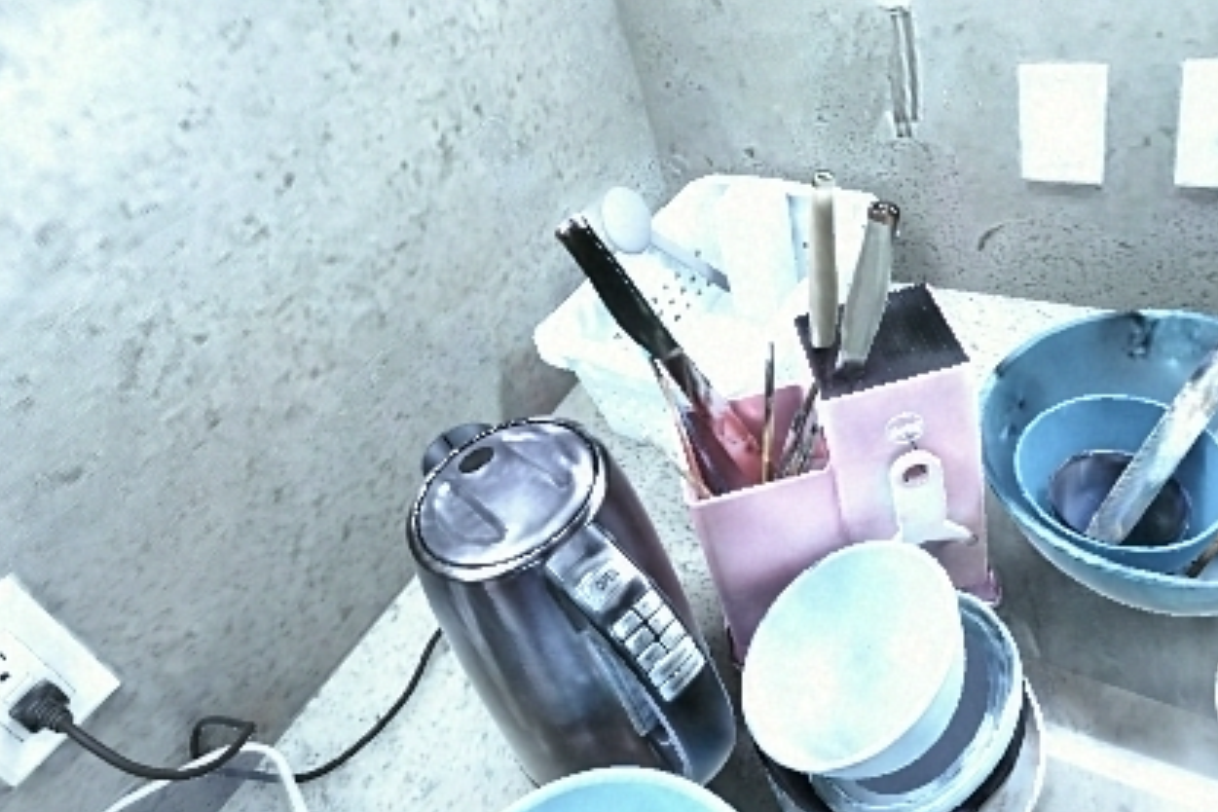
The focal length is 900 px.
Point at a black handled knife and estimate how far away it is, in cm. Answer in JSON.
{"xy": [614, 281], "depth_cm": 61.0}
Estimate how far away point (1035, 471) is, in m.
0.688
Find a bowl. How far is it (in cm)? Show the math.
Location: (854, 629)
Edge pixels: (852, 546), (852, 779)
Apparent size = 779 - 546 = 233 px
Actual size: about 14.7 cm
Distance = focal length * actual size / apparent size = 900 * 14.7 / 233 = 56.8 cm
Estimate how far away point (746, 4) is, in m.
0.876
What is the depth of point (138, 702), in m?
0.601
